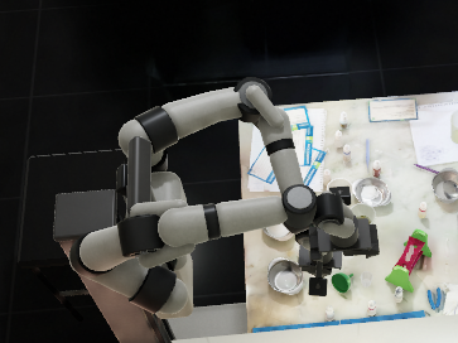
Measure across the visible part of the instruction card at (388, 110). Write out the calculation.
True size ≈ 14.0 cm
Edges: (368, 111), (417, 109)
Apparent size = √((417 − 368)² + (111 − 109)²) = 49 px
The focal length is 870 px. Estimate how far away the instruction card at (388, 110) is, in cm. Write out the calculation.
Distance = focal length × true size / apparent size = 870 × 14.0 / 49 = 248.6 cm
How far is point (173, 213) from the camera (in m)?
1.518
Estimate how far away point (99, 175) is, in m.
2.763
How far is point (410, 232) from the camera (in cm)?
229.7
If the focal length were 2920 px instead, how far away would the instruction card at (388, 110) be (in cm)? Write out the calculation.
Distance = focal length × true size / apparent size = 2920 × 14.0 / 49 = 834.3 cm
